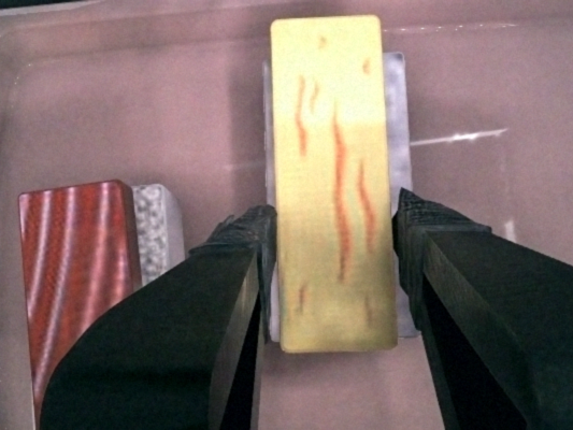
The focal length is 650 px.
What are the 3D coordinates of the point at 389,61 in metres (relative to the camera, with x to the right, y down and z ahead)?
(0.026, -0.039, 0.165)

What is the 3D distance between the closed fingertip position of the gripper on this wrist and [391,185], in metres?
0.020

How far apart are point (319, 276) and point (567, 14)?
110 millimetres

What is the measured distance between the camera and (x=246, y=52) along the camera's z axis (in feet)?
0.620

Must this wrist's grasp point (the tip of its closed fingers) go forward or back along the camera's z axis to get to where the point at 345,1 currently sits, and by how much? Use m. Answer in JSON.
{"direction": "forward", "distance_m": 0.031}

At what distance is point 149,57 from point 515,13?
10.5 cm

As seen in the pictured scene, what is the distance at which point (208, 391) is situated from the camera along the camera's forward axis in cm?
7.4

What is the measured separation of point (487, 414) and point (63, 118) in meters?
0.140

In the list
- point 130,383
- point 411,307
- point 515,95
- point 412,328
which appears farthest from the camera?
point 515,95

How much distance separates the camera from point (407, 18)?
0.608ft

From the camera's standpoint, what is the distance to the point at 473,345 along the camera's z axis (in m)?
0.094

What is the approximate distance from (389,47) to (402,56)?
2.4cm

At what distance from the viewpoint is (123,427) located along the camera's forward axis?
2.88 inches

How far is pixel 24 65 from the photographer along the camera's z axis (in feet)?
0.622

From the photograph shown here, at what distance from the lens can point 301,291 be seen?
14.1cm

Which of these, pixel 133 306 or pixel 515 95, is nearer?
pixel 133 306

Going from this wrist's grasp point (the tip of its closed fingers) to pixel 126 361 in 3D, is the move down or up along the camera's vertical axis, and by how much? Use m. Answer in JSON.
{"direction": "down", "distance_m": 0.018}

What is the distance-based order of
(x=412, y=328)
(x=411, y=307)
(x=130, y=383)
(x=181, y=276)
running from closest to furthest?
(x=130, y=383)
(x=181, y=276)
(x=411, y=307)
(x=412, y=328)

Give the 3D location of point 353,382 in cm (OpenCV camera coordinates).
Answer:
(1.8, 4.5, 17.5)

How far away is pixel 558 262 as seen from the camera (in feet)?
0.322

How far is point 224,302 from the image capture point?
0.310ft

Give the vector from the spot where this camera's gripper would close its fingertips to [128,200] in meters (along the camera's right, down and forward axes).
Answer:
(-0.049, -0.003, 0.006)

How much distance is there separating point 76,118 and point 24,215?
0.045 m

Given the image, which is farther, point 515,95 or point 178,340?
point 515,95

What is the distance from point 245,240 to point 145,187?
4.6cm

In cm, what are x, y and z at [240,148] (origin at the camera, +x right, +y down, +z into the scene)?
(-1.3, -1.9, 18.5)

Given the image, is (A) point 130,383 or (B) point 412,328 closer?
(A) point 130,383
